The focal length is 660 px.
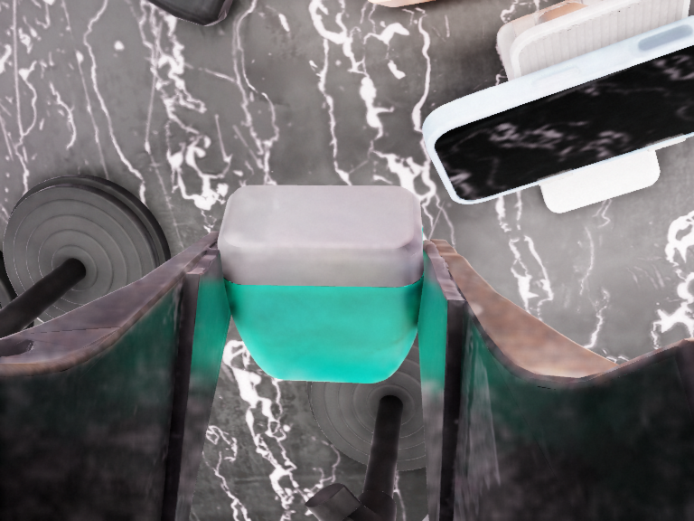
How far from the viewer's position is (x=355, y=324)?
5.80 inches

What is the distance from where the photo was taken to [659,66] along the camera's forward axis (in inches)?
10.00

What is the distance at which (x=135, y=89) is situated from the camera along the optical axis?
0.404m

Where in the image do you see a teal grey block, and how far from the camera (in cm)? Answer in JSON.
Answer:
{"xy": [311, 300], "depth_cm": 14.2}

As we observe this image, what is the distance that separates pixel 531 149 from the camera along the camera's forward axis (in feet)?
0.965

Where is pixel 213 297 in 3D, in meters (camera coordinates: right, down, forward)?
(-0.027, 0.007, 0.132)

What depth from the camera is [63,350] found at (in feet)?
0.260

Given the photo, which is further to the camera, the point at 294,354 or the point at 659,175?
the point at 659,175

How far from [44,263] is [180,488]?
353mm

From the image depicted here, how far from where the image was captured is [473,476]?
9.7 centimetres

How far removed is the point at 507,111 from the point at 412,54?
0.124m

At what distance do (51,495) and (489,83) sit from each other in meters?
0.342

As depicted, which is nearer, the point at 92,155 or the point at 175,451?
the point at 175,451

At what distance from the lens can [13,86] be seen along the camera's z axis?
0.415 metres

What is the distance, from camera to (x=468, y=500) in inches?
3.97

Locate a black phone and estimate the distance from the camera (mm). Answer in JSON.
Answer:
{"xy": [607, 88], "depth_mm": 261}

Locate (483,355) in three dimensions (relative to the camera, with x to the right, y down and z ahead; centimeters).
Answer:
(1.9, 1.3, 9.1)

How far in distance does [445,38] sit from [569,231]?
13.3 cm

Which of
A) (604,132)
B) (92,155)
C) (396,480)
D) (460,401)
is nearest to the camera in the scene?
(460,401)
